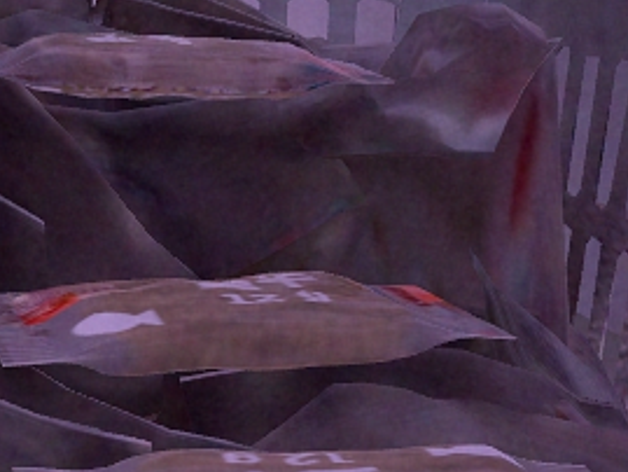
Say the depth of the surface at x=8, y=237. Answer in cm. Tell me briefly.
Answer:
Depth: 28.1 centimetres.
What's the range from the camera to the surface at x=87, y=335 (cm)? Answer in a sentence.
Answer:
The surface at x=87, y=335 sits about 23.6 centimetres away.
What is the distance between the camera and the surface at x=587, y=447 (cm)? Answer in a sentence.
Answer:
Its depth is about 24.9 centimetres.
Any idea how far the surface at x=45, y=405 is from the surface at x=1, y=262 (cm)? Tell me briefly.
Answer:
5.5 centimetres
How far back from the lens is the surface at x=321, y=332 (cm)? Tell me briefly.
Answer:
Roughly 24.2 centimetres from the viewpoint.
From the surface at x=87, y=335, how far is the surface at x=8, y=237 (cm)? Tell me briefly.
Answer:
Around 5.0 centimetres, point to point.
